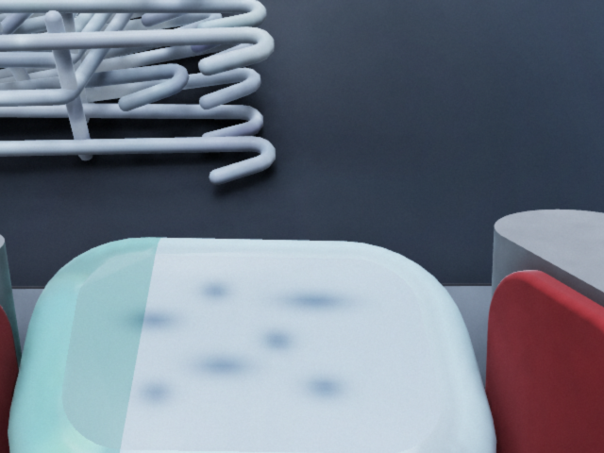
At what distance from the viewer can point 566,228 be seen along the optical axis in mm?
96

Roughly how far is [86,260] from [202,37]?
64 mm

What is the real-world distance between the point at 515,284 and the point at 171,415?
42 mm

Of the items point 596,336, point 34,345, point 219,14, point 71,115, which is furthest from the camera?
point 219,14

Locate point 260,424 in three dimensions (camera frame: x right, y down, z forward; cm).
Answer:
(-0.5, 2.3, 8.6)

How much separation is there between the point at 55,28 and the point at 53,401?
87 mm

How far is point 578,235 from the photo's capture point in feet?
0.305

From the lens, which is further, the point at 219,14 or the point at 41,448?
the point at 219,14

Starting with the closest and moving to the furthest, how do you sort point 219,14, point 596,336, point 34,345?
1. point 596,336
2. point 34,345
3. point 219,14

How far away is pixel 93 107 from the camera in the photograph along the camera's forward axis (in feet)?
0.579

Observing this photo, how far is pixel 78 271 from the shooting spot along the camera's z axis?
10.2cm

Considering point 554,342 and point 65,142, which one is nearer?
point 554,342

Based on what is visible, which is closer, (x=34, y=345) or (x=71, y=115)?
(x=34, y=345)

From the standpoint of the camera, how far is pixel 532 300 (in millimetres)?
83

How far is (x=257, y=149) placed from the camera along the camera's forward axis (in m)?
0.170

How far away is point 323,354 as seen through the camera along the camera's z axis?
9.3 cm

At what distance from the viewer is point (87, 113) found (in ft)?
0.579

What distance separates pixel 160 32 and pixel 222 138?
0.096 ft

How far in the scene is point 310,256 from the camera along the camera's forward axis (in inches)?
4.11

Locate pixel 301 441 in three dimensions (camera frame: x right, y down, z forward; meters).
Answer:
(0.000, 0.024, 0.085)

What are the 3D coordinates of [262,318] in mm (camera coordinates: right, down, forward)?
(-5, 12, 97)
